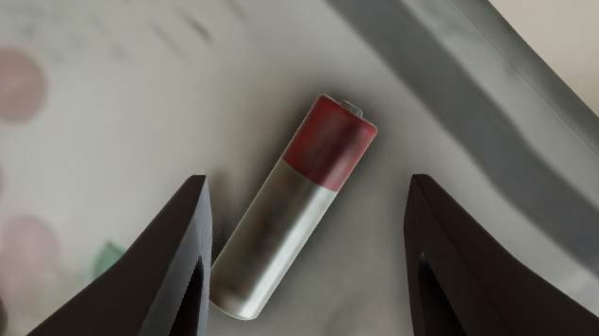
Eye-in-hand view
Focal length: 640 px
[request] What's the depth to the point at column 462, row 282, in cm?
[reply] ~8.7cm
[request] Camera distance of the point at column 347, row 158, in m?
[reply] ~0.127m
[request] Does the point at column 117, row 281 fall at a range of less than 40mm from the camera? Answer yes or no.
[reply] No
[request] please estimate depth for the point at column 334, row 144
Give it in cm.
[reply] ~12.5cm
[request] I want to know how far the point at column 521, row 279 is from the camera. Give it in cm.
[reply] ~8.1cm
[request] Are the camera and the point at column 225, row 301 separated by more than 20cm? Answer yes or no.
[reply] No
